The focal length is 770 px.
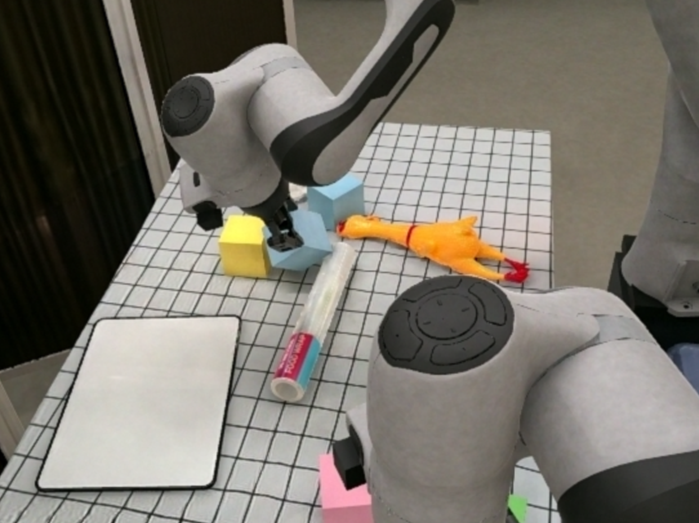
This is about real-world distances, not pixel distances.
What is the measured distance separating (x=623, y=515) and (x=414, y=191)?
3.579ft

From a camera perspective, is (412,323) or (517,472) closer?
(412,323)

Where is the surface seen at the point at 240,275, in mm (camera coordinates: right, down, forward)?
(-178, 22, 1253)

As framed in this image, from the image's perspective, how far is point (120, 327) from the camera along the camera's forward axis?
1.168 m

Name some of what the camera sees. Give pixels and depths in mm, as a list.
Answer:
- yellow foam cube (248, 236): 1220 mm
- plastic wrap roll (302, 354): 1056 mm
- white board (179, 403): 1049 mm
- orange rubber chicken (423, 238): 1243 mm

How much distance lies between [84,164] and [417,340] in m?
1.386

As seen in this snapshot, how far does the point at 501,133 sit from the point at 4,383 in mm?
1469

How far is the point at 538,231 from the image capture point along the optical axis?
1.310m

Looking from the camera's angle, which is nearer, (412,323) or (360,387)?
(412,323)

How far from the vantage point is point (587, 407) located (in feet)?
1.295

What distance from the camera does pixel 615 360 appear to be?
40.7cm

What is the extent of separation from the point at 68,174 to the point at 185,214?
0.379 m

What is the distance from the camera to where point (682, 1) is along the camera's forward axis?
0.865m

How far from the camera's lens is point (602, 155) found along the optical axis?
9.207ft

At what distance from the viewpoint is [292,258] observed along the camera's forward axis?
1191 millimetres

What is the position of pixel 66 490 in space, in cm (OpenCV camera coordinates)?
(-34.9, 28.2, 95.2)

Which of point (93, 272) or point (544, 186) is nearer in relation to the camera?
point (544, 186)

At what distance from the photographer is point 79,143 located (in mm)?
1584
